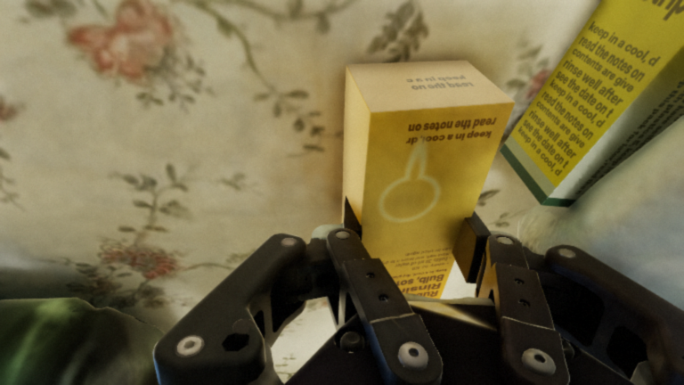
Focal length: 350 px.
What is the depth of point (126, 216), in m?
0.16
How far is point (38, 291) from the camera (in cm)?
18.5
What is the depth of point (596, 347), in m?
0.11
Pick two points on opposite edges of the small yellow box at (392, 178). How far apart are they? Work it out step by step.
Actual span ≈ 5.8 cm
Edge pixels: (343, 177), (485, 180)
Span in pixels = √((485 - 343)² + (180 - 177)²) = 142 px
